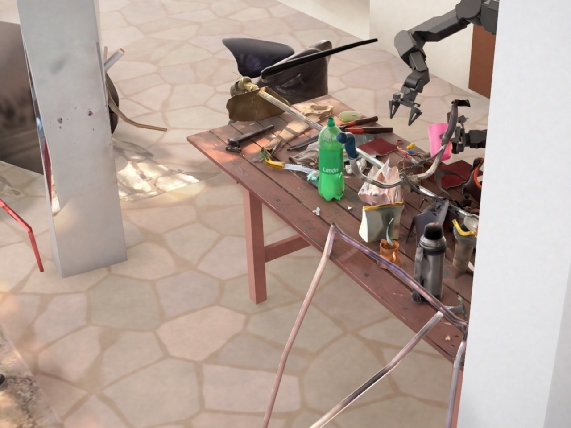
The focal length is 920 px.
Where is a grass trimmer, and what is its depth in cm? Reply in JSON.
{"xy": [266, 104], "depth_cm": 422.9}
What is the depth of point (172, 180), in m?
5.436
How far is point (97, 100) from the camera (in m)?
4.273
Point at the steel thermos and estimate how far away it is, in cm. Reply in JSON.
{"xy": [424, 273], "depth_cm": 299.6}
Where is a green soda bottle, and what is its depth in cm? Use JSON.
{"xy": [327, 141], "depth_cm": 347.2}
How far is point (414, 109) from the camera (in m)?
3.932
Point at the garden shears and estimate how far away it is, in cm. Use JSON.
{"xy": [353, 124], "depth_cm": 409.8}
